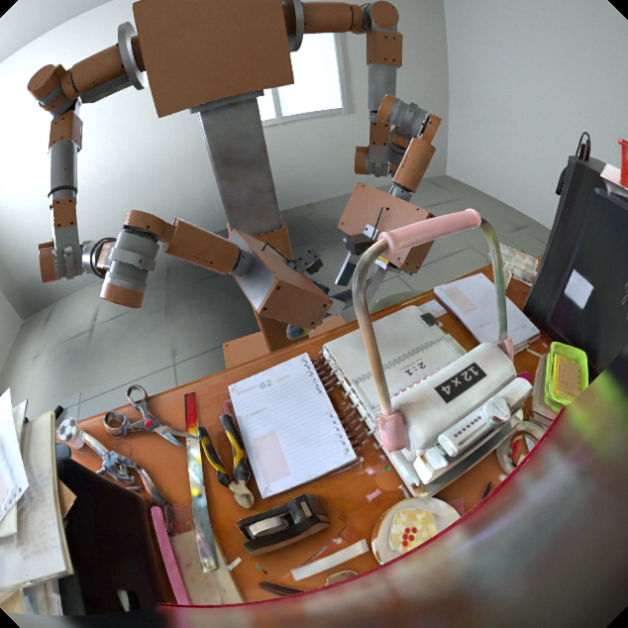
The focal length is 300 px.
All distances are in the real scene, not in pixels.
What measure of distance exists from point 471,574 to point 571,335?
21.72 inches

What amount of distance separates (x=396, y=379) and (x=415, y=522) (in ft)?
0.73

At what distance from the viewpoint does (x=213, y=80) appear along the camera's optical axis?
40.3cm

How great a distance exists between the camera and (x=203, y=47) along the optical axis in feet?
1.15

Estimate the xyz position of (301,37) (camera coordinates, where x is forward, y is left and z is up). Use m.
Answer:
(0.404, 0.024, 0.546)

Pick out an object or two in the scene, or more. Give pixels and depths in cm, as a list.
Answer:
- white ring bound planner [263, 402]: 47.7 cm
- black tape dispenser [298, 515]: 31.1 cm
- long ruler [207, 536]: 32.2 cm
- flat rectangular slab [184, 572]: 27.9 cm

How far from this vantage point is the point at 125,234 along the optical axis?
235 millimetres

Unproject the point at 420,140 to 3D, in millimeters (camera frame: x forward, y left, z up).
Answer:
(361, -155, 253)

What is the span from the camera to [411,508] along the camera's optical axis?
12.56 inches

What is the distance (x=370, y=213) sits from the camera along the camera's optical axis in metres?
0.43

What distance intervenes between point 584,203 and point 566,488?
1.535ft

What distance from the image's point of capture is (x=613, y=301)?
0.32 metres

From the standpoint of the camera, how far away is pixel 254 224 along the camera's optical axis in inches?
25.71

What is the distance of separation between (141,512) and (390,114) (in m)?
0.71

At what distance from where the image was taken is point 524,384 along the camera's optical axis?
0.30 metres

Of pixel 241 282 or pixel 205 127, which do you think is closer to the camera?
pixel 241 282

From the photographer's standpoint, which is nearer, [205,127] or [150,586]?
[150,586]

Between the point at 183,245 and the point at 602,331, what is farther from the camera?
the point at 602,331
